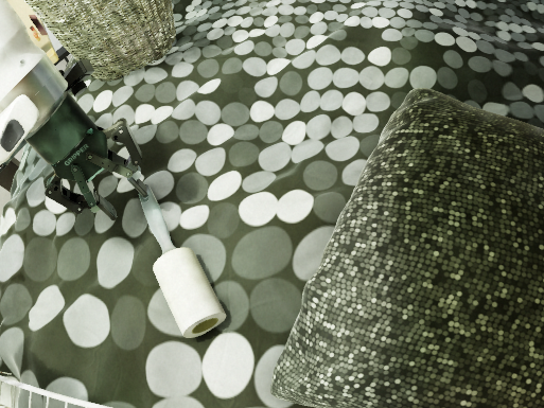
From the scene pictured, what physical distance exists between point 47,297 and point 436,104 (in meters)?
0.65

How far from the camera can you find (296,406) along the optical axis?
423 millimetres

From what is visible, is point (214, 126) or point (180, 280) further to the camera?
point (214, 126)

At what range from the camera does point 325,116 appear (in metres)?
0.59

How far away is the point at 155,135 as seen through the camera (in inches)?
24.50

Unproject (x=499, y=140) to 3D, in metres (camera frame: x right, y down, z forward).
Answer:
(0.255, -0.077, 0.389)

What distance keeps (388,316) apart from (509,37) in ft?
2.02

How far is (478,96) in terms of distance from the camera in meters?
0.56

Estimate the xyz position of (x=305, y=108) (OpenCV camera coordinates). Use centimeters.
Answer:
(5.1, -15.4, 62.2)

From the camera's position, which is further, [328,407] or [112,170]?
[112,170]

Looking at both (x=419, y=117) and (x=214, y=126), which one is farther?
(x=214, y=126)

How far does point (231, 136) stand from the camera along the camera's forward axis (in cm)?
62.8

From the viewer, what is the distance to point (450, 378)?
1.011 ft

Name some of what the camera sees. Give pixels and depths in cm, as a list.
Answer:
- lint roller (183, 295): 46.6 cm
- dark speckled pillow (512, 243): 32.9 cm
- wicker basket (130, 54): 62.6 cm

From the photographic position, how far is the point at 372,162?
0.47 meters

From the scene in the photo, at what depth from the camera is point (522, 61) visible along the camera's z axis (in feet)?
1.85

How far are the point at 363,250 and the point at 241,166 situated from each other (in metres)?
0.26

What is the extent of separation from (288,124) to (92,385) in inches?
19.37
